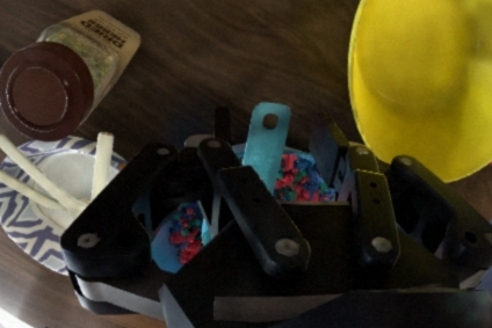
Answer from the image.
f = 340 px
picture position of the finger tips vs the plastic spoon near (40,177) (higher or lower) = higher
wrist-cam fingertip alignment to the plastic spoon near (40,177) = left: 6.2 inches and down: 2.4 inches
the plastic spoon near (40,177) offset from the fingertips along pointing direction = 1.4 inches
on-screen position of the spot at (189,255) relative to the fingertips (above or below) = below
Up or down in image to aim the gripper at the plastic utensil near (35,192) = down
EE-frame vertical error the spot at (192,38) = up: 1.2 inches
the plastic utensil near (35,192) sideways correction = left: 6.7 inches
